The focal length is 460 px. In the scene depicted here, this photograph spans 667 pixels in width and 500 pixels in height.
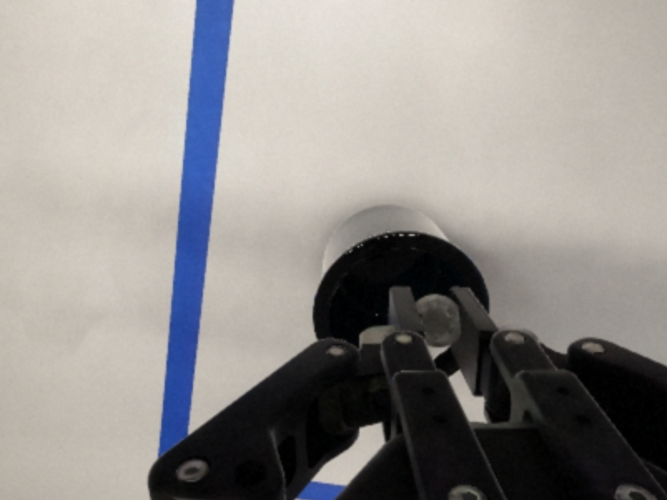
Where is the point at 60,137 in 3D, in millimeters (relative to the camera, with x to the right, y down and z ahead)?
(-189, -79, 325)

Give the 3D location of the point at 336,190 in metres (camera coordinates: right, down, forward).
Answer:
(0.003, -0.044, 0.336)

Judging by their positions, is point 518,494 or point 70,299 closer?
point 518,494

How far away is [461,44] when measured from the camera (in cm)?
30.4

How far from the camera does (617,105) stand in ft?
1.037

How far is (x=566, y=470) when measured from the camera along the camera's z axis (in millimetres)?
78

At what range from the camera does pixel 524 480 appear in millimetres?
79

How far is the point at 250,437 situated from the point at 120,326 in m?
0.326

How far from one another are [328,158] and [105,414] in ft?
0.959

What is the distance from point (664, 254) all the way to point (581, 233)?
0.232 feet

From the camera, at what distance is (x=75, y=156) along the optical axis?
33.0cm

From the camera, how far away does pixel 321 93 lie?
31.5cm

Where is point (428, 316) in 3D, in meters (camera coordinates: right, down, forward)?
(0.032, 0.023, 0.156)

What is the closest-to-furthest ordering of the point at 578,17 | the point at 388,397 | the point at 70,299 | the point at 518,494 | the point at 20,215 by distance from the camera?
1. the point at 518,494
2. the point at 388,397
3. the point at 578,17
4. the point at 20,215
5. the point at 70,299

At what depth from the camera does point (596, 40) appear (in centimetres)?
30.3

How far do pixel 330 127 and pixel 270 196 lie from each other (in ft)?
0.217

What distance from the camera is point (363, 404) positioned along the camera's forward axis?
11.8cm

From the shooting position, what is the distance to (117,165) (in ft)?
1.087

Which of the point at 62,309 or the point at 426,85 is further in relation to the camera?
the point at 62,309

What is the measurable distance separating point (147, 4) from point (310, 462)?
30.2 cm

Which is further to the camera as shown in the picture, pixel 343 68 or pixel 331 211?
pixel 331 211

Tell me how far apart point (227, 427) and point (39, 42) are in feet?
1.061

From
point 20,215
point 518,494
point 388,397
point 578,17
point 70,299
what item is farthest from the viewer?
point 70,299
